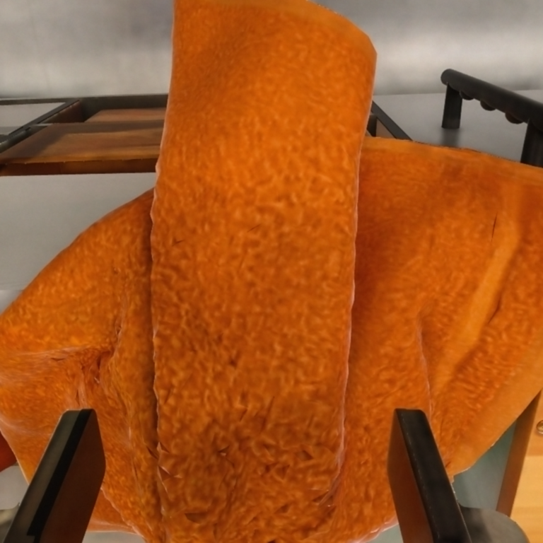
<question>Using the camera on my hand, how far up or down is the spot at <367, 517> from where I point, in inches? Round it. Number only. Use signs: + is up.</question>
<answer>-2</answer>
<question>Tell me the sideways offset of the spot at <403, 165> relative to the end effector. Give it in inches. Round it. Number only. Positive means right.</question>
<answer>+2</answer>
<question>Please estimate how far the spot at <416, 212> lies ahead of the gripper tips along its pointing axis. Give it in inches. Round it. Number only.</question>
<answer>3</answer>
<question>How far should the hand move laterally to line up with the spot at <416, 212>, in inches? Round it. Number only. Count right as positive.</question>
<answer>+2</answer>
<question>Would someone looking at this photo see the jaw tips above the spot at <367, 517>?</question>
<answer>yes</answer>
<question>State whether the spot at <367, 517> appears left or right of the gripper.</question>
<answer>right</answer>
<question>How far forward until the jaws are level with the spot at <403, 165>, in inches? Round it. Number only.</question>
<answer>3</answer>
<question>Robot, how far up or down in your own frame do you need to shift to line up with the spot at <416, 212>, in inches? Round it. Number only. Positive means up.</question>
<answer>+1</answer>
